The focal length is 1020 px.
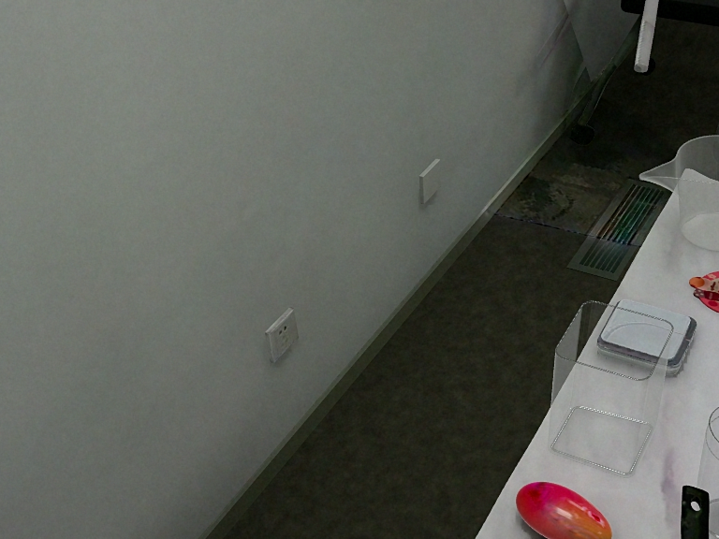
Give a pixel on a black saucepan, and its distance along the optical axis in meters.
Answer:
(697, 529), 0.986 meters

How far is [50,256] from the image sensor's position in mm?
1501

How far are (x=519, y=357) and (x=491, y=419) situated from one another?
8.83 inches

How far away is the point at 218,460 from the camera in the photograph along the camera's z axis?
6.727 feet

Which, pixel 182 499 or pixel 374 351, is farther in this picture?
pixel 374 351

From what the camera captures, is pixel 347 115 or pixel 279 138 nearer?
pixel 279 138

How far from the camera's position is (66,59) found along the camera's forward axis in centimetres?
142.8

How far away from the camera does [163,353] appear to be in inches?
70.80

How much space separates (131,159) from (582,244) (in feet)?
5.26

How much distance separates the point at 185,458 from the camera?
1946mm

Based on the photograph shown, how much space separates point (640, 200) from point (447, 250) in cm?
65.8

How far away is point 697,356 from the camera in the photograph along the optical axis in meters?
1.42

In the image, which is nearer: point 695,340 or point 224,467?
point 695,340

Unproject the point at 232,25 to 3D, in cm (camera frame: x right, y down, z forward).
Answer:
(-21.3, -41.1, 172.6)

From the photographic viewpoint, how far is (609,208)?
117.87 inches

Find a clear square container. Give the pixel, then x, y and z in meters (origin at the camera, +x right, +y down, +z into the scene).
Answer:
(588, 414), at (0.275, 0.174, 1.217)

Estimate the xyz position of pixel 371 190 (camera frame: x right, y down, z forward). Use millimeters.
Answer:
(27, -180, 2315)

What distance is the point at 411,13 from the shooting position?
2.26 meters

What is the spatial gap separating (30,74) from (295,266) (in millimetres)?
832
